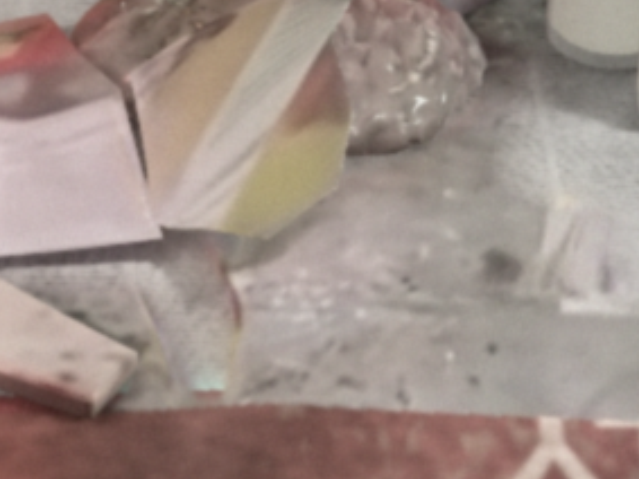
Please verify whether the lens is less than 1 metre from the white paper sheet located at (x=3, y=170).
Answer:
No.
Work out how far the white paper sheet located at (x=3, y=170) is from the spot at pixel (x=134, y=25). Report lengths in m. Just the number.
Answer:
0.13
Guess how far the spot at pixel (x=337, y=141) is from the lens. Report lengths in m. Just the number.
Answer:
1.72
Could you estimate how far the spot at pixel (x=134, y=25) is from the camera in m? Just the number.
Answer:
1.86
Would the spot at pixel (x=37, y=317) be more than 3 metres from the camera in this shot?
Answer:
No.
